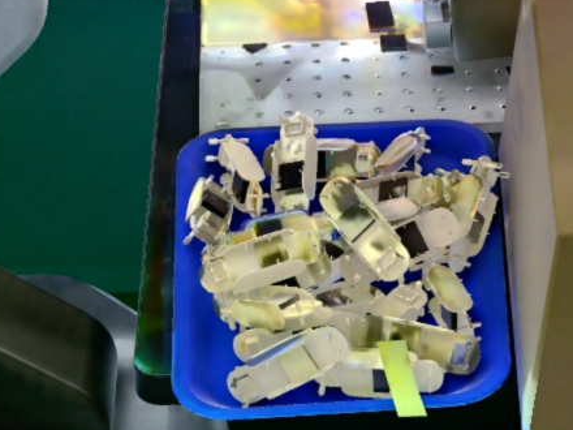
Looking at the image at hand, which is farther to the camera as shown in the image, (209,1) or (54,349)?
(54,349)

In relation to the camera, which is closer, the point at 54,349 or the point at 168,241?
the point at 168,241

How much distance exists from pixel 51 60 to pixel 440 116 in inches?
57.29

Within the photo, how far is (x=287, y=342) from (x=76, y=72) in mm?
1688

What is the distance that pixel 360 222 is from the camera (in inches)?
75.67

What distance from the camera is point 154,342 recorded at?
6.319 feet

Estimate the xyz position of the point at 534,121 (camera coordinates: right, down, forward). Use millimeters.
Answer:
(177, -66, 1885)

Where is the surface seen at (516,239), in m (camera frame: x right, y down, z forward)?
(0.168, 0.018, 1.936)

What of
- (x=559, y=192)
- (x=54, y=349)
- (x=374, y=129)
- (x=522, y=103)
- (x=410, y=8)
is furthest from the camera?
(x=54, y=349)

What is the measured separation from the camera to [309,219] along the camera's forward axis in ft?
6.575

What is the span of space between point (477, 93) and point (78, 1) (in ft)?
5.075

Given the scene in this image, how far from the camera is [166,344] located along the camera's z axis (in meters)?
1.923

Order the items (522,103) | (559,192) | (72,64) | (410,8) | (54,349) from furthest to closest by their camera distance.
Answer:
(72,64)
(54,349)
(410,8)
(522,103)
(559,192)

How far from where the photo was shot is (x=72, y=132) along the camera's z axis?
11.068 feet

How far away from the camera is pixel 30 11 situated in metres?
2.149

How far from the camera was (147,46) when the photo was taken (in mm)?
3525

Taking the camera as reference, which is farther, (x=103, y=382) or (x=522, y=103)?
(x=103, y=382)

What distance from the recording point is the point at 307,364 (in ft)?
6.035

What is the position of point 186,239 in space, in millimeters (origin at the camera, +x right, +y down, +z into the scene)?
(-74, 18, 1979)

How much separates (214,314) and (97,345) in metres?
0.569

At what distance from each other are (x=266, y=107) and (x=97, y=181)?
1166 mm

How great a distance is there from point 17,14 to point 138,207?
1102mm

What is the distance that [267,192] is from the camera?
206.1 centimetres
